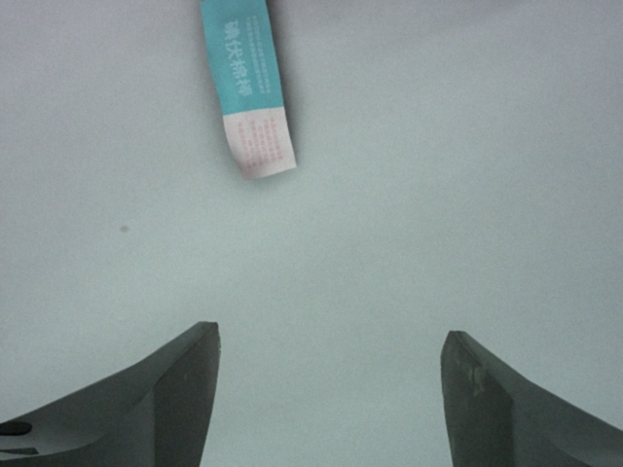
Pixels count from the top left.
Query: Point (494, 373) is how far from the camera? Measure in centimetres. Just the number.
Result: 11.0
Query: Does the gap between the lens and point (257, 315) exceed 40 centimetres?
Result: no
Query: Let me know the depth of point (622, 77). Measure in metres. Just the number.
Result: 0.233
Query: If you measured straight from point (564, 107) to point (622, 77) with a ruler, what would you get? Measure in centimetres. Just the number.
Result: 2.6
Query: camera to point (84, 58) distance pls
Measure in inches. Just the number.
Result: 9.3
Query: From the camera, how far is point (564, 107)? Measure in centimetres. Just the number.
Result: 23.5
